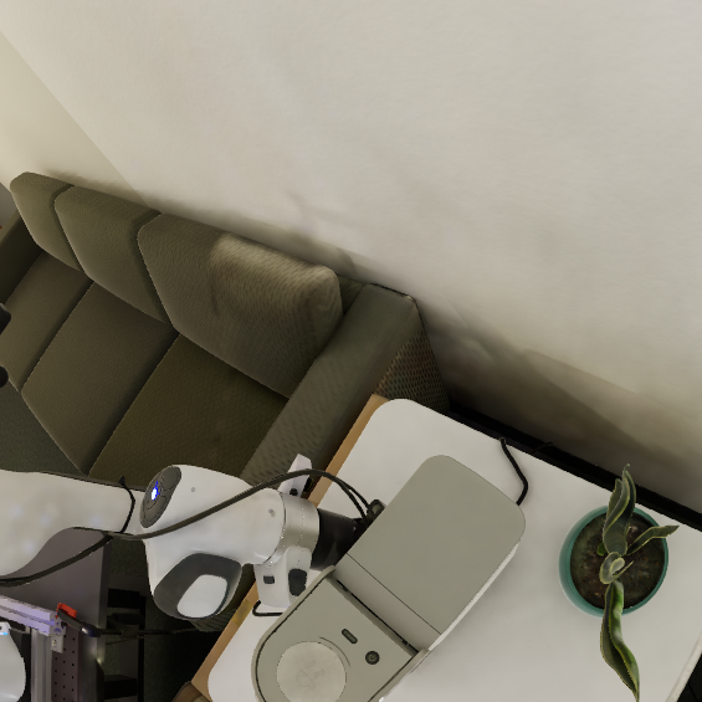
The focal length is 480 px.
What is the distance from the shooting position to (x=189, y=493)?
42.5 centimetres

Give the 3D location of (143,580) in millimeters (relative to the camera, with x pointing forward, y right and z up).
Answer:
(1348, -671, -744)

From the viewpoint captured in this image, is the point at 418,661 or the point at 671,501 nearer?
the point at 418,661

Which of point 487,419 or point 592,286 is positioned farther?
point 487,419

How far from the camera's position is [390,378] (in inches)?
37.27

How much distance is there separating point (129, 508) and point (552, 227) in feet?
1.978

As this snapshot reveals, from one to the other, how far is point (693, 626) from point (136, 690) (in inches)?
59.73

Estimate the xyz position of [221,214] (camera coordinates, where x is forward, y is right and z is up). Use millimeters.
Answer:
(1085, -304, 323)

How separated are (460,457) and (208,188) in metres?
0.761

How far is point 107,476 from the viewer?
1171mm

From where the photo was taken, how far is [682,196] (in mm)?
374

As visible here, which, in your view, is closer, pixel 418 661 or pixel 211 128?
pixel 418 661

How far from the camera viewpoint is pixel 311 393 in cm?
87.9

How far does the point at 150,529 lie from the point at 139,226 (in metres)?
0.904

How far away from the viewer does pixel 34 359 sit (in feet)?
5.024

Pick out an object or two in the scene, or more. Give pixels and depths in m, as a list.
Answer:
- green plant (604, 567): 0.351 m
- grey coffee machine (394, 572): 0.374 m

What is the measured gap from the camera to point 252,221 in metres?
1.026

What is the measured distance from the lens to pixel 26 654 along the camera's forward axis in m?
0.613
